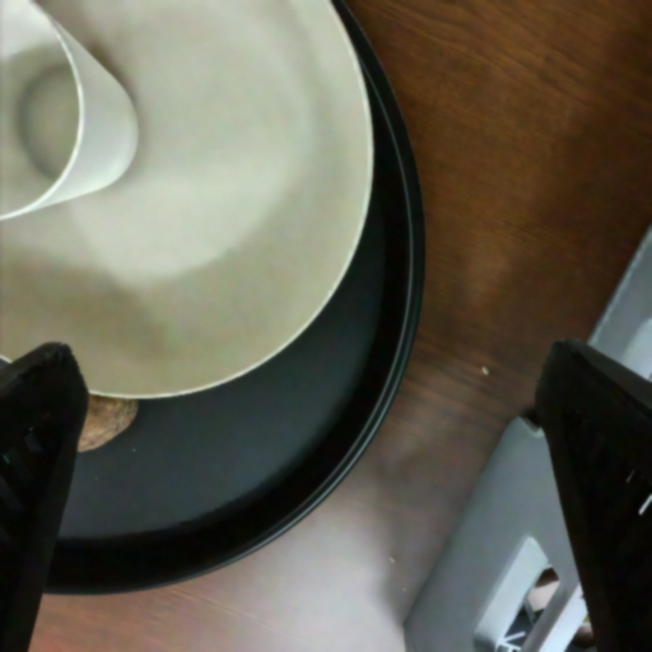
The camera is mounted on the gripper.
pixel 401,316 camera range = 0.262 m
further back: pixel 148,581 or pixel 453,57 = pixel 148,581
distance camera to pixel 431,334 = 0.288 m
